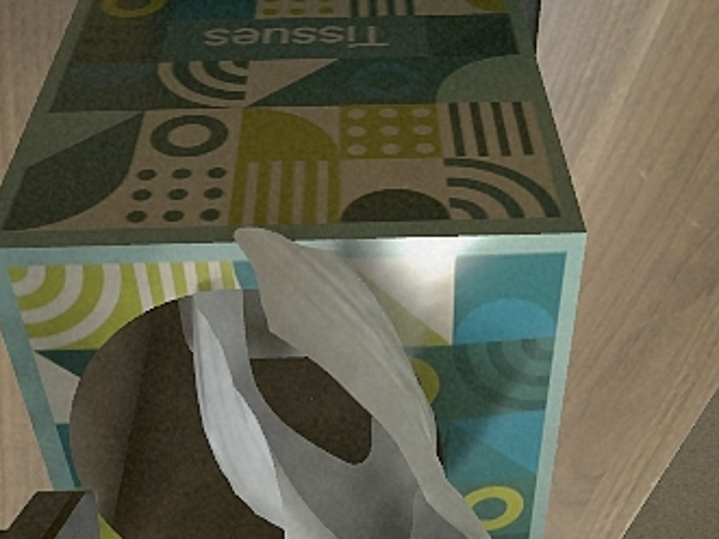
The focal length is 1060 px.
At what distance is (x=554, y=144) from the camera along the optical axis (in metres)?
0.21

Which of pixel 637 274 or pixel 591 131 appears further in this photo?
pixel 637 274

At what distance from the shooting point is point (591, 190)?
44.3 cm

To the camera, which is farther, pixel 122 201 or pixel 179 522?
pixel 179 522

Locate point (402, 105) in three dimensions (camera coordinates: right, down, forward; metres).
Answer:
(0.009, -0.034, 0.223)

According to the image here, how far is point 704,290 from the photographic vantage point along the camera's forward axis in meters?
0.48

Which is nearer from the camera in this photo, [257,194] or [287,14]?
[257,194]

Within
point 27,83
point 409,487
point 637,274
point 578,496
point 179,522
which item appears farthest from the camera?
point 578,496

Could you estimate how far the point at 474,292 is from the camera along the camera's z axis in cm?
19.5

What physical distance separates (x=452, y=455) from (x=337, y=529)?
0.137ft

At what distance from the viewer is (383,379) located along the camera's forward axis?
0.18m

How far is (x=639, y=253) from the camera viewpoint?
1.525 feet

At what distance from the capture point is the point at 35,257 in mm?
190

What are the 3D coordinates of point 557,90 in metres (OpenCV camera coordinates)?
(0.077, -0.070, 0.412)

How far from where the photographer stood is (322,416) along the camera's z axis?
0.30 metres

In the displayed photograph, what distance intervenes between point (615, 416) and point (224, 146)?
0.37 meters

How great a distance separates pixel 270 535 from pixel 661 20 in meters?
0.24

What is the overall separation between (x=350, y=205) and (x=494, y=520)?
8.7cm

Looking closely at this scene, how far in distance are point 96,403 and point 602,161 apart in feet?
0.81

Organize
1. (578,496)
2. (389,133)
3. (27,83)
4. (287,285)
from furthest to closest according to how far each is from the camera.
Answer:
(578,496) → (27,83) → (389,133) → (287,285)

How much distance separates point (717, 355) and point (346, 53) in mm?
330

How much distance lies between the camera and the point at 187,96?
227 mm

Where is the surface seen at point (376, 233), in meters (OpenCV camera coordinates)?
(0.003, -0.006, 0.189)
